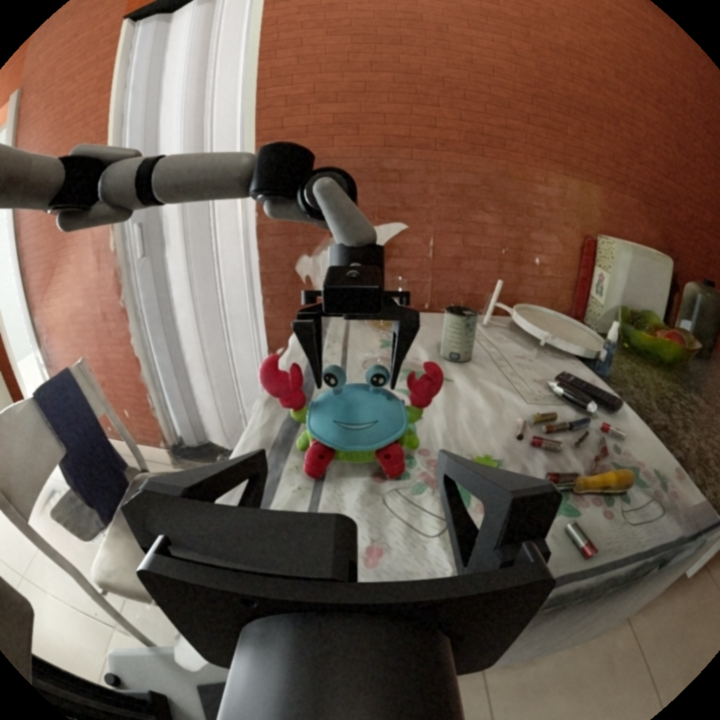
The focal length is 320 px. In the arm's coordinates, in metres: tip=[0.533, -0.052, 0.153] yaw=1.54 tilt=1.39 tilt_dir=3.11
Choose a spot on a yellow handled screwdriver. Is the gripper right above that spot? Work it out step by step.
Yellow handled screwdriver: at (624, 479)
Going straight down, the gripper lands at: (353, 589)
Gap right in the picture ~ 0.340 m
Gap up in the picture ~ 0.069 m
Picture right, in the arm's axes = (cos(yaw), sin(yaw)) = (cos(1.54), sin(1.54)) = (0.031, 1.000)
Picture up, in the arm's axes = (-sin(yaw), cos(yaw)) = (-1.000, 0.031)
Move = gap right * picture right + gap up * picture up = 0.340 * (0.031, 1.000) + 0.069 * (-1.000, 0.031) = (-0.058, 0.342) m
Goal = tip + move = (0.533, -0.052) + (-0.058, 0.342) = (0.475, 0.290) m
Distance to move = sqrt((-0.058)**2 + 0.342**2) = 0.347 m
Lined up (within 0.02 m)? 0.347 >= 0.02, so no
